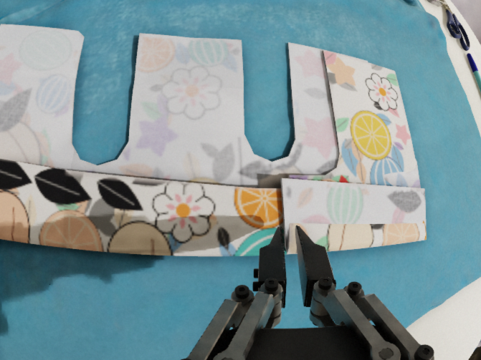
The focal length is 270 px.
<question>Which of the two, the spot at pixel x=239, y=69 or the spot at pixel x=16, y=16, is closer to the fingers of the gripper?</question>
<answer>the spot at pixel x=239, y=69</answer>
<question>With respect to the gripper, is the spot at pixel x=386, y=124 located on the left or on the right?</question>
<answer>right</answer>
<question>After going 4.4cm forward, am I still short of the spot at pixel x=386, y=124?</question>
<answer>yes</answer>
<question>Wrist camera view: which way, up or down, to aim the gripper at the spot at pixel x=386, y=124?</question>
<answer>up</answer>
